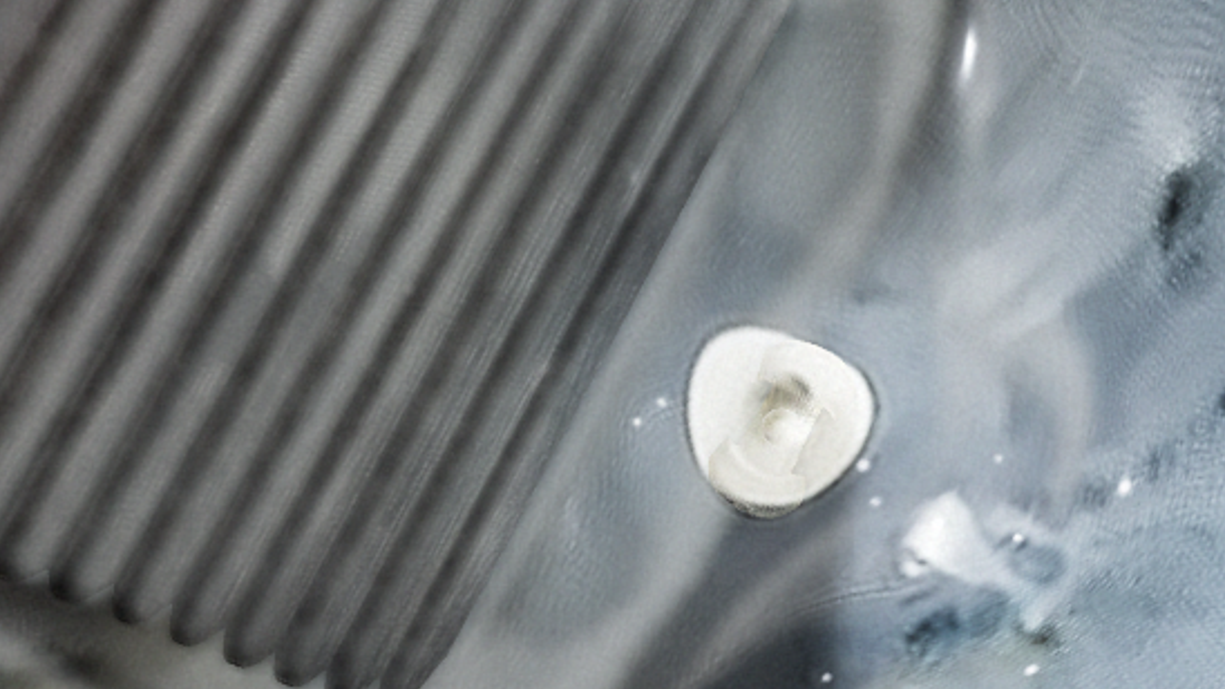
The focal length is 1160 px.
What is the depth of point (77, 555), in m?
0.363
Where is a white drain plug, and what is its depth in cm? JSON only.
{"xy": [781, 432], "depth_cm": 40.4}
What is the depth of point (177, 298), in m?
0.370
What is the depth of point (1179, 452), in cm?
32.2
